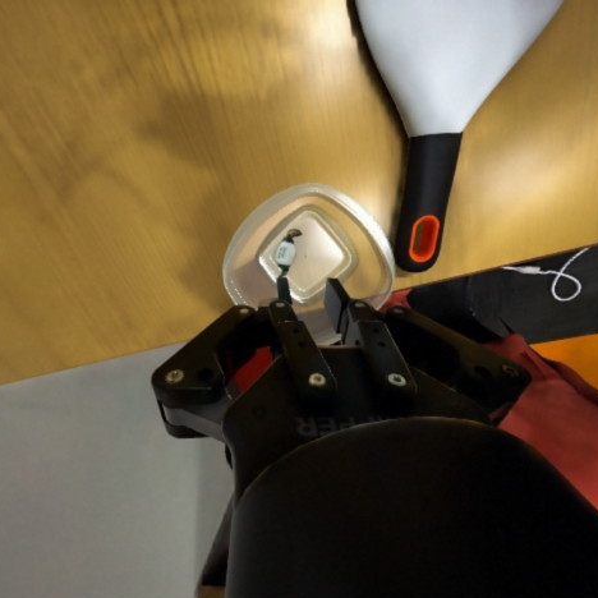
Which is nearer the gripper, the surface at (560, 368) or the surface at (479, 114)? The surface at (479, 114)
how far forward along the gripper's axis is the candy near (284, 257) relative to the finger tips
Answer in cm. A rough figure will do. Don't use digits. Seven centimetres
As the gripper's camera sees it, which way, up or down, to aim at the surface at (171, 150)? Up
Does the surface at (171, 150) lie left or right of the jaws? Left
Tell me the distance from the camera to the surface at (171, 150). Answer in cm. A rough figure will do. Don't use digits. Twenty-two centimetres
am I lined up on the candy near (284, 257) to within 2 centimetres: Yep
